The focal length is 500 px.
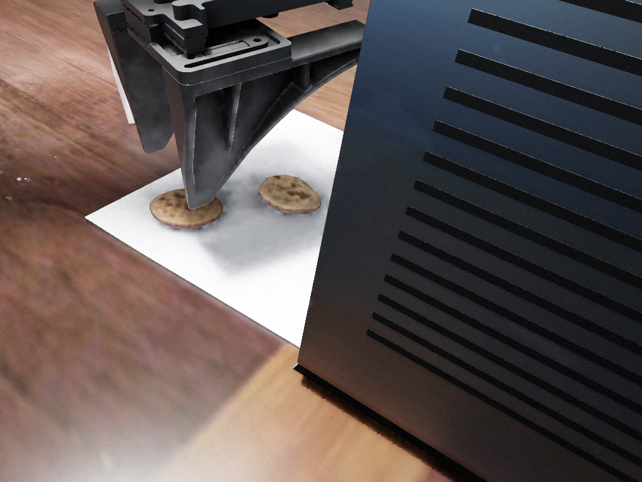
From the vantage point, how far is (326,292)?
0.593 feet

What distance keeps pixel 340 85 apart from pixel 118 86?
0.208 meters

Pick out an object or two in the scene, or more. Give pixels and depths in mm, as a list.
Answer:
- round cookie [289, 194]: 311 mm

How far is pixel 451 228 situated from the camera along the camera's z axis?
0.141m

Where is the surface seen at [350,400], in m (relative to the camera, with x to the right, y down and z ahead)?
(0.012, 0.068, 0.213)

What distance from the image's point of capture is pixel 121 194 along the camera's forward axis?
0.304m

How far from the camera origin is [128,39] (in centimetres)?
24.9

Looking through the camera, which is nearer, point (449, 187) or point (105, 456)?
point (449, 187)

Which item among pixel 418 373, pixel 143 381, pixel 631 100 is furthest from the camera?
pixel 143 381

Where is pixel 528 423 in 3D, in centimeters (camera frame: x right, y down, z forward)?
(6.6, 5.9, 16.0)

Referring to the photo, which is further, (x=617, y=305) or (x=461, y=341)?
(x=461, y=341)

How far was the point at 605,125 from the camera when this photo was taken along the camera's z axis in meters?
0.108

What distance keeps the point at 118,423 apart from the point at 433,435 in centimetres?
12.0

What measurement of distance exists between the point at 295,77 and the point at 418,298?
5.16 inches

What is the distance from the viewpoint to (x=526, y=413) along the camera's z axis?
158mm

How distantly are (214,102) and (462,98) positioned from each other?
0.433 ft

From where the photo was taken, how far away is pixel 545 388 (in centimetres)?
14.9

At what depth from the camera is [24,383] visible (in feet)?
0.652
